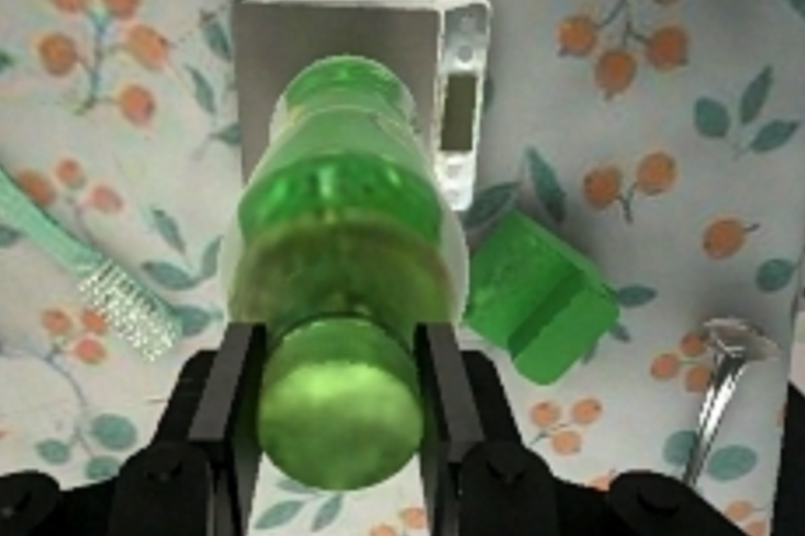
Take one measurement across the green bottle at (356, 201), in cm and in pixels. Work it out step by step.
Physical size ≈ 5.0 cm
Endpoints: (235, 204), (447, 199)
Size in the image = √((447 - 235)² + (204 - 199)²) = 212 px
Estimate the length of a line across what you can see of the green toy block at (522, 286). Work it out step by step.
Physical size ≈ 7.9 cm
Endpoints: (479, 247), (587, 347)
Size in the image = √((587 - 479)² + (347 - 247)²) = 147 px
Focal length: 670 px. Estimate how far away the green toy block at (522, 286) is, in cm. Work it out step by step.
Depth = focal length × physical size / size in the image = 670 × 7.9 / 147 = 36.0 cm
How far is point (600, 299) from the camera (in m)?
0.337
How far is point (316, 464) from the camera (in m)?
0.121
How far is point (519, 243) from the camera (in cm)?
35.2
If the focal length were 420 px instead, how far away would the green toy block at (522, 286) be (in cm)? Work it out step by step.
Depth = focal length × physical size / size in the image = 420 × 7.9 / 147 = 22.6 cm
